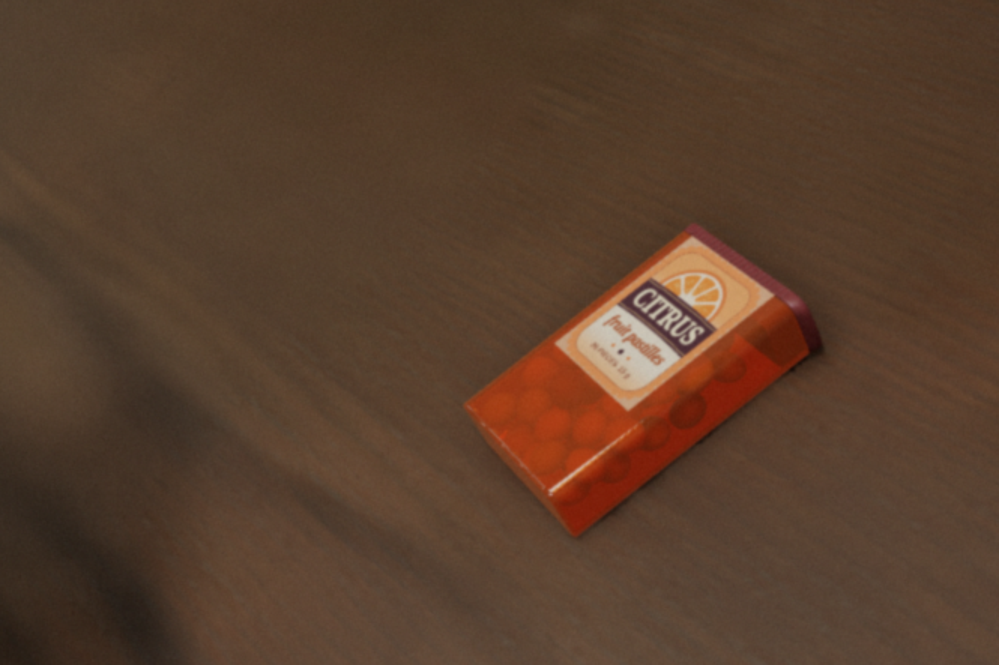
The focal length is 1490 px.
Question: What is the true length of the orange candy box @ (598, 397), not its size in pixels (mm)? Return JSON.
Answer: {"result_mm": 63}

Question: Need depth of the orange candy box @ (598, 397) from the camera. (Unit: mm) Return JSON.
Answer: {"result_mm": 291}

